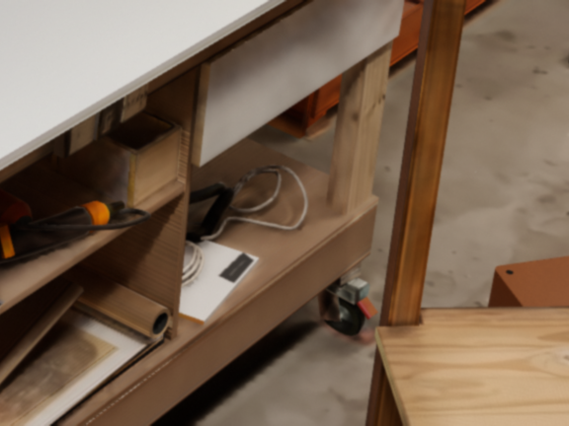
Question: How far back from the lens is the white drawer at pixel x=246, y=75? Roughly is fine.
Answer: Approx. 3.2 m.

Question: How far back from the lens is pixel x=261, y=91? Roughly is fine.
Answer: Approx. 3.2 m.

Question: How far back from the lens is pixel x=89, y=136? Roughly is fine.
Answer: Approx. 2.8 m.

Question: How far back from the lens is pixel x=420, y=287? Roughly is fine.
Answer: Approx. 3.0 m.

Question: How far back from the lens is pixel x=246, y=337? Roughly is fine.
Answer: Approx. 3.5 m.

Question: How far back from the lens is pixel x=379, y=175? Roughly is fine.
Answer: Approx. 4.3 m.

Question: Is the distance from the camera to pixel x=310, y=419 smaller than the distance from the camera to pixel x=539, y=162? Write 1 for yes and 0 for no.
Answer: 1

